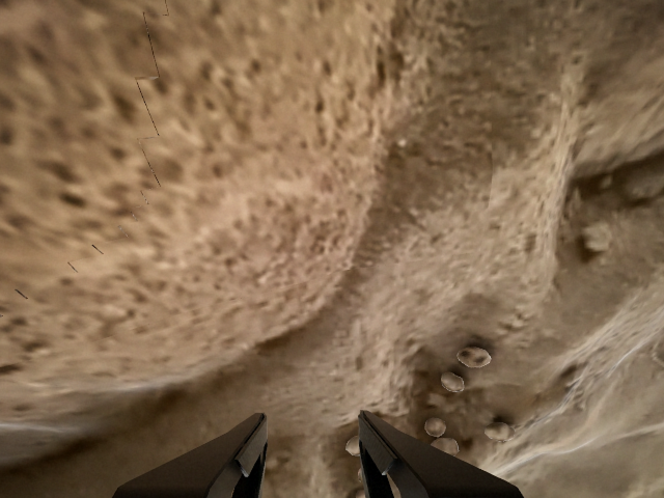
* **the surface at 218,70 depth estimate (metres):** 0.133
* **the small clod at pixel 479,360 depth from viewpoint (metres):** 0.287
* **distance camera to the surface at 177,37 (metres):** 0.119
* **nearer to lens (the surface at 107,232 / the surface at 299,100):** surface at 107,232
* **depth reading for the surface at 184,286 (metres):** 0.181
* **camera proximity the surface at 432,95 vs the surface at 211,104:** surface at 211,104
